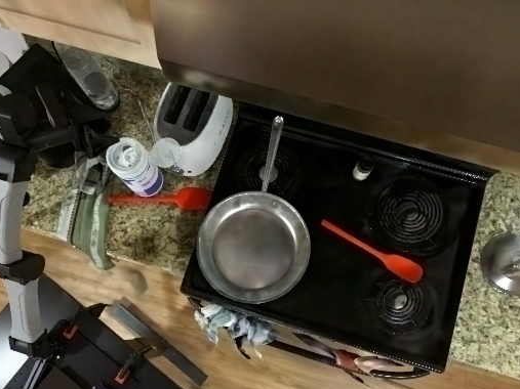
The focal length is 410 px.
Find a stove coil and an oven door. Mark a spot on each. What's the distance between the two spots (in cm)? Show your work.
Stove coil: at (410, 212), depth ~ 117.9 cm
Oven door: at (235, 320), depth ~ 121.7 cm
Offset in the image plane ~ 59.7 cm
Depth offset = 121.7 - 117.9 = 3.8 cm
Straight-line distance = sqrt(offset in the image plane**2 + depth offset**2) = sqrt(59.7**2 + 3.8**2) = 59.8 cm
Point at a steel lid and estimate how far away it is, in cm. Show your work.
Location: (505, 271)
Opposite edges: (512, 233), (512, 295)
Span in the image = 295 - 233 = 62 px
Physical span ~ 18.5 cm
Depth = focal length * physical span / span in the image = 410 * 18.5 / 62 = 122.3 cm
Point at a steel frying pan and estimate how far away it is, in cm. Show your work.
Location: (255, 235)
Opposite edges: (234, 193), (310, 247)
Span in the image = sqrt((310 - 234)**2 + (247 - 193)**2) = 93 px
Physical span ~ 26.0 cm
Depth = focal length * physical span / span in the image = 410 * 26.0 / 93 = 114.6 cm
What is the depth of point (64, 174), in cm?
132.0
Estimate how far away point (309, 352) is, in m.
1.198
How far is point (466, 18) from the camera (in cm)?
37.6
